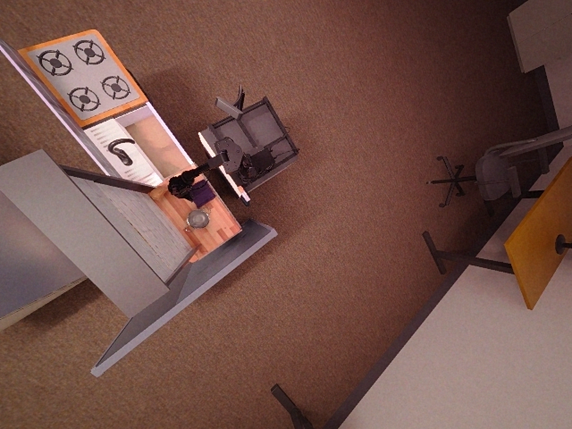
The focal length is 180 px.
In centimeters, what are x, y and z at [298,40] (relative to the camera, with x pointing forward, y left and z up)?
(159.4, -11.7, 156.6)

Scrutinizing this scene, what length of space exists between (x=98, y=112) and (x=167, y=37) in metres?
0.99

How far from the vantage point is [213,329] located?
140.4 centimetres

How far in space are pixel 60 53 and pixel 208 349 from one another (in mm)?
1861

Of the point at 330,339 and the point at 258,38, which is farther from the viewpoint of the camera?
the point at 330,339

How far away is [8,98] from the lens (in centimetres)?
102.0

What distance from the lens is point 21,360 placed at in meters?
1.06

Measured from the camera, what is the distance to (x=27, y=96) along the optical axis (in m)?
1.04

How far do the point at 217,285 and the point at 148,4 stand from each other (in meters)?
2.08

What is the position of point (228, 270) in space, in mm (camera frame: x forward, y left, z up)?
(782, 255, -247)

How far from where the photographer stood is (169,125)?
1.28m

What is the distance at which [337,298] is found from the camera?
177.9 cm

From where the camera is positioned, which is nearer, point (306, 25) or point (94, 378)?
point (94, 378)

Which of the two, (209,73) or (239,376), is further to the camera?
(239,376)

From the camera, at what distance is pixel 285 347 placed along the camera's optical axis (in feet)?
5.27

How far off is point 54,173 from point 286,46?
191.6cm

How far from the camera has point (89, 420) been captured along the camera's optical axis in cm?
116.6
